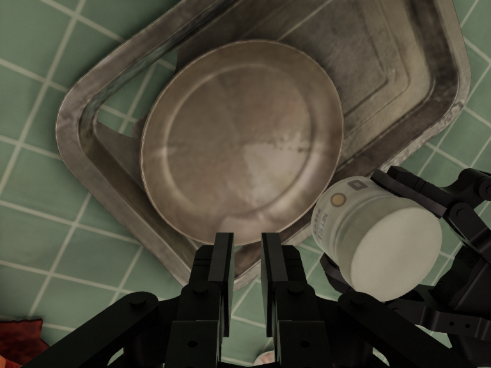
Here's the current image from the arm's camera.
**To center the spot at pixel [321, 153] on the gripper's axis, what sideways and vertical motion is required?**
Right 5.2 centimetres and down 1.0 centimetres.

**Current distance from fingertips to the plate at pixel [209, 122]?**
Approx. 13.9 centimetres.

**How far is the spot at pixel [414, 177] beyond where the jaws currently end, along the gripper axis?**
Approx. 7.4 centimetres.

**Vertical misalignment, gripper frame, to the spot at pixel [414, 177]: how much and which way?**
Up 0.6 centimetres.

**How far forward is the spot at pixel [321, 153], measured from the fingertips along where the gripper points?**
Approx. 16.4 centimetres.

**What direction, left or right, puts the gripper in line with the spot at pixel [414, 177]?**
Right.

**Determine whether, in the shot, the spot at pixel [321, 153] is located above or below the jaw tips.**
Above.

